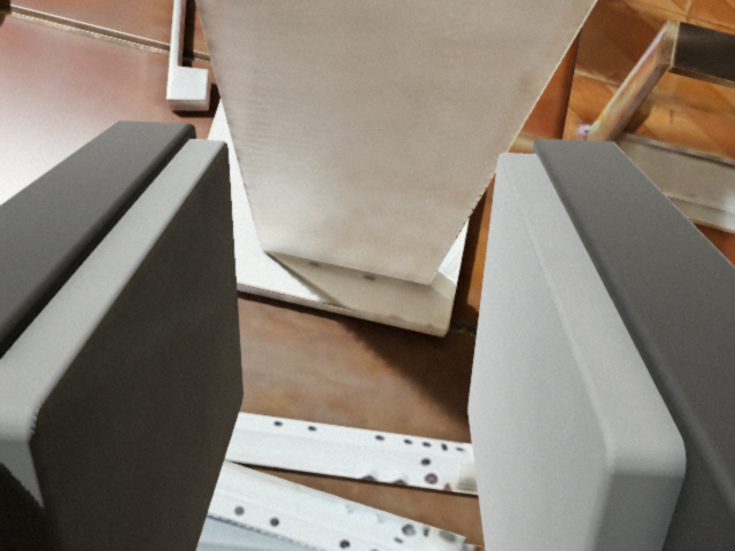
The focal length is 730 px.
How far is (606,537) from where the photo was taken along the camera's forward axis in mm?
29

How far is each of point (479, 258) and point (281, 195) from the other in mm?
162

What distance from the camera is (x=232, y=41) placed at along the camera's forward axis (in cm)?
19.9

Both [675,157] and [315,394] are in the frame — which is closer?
[315,394]

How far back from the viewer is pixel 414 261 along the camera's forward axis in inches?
14.54

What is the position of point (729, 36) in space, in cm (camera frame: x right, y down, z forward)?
(51.0, -33.7, 102.2)

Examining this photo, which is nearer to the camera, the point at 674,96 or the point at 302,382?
the point at 302,382

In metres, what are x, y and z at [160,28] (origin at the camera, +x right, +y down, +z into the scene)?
(-0.133, -0.158, 0.465)

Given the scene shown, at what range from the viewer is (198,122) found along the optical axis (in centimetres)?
44.7

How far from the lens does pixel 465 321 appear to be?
42.3 centimetres

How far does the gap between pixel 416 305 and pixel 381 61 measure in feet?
0.751

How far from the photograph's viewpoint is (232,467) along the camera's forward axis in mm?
375

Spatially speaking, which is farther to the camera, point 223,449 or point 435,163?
point 435,163

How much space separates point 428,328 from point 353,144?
181mm

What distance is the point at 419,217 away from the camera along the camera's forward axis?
0.995ft

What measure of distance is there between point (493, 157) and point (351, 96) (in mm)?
51

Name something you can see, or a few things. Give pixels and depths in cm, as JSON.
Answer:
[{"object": "silver bar handle", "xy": [192, 91], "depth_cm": 43.8}]

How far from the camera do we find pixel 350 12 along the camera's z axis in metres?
0.173
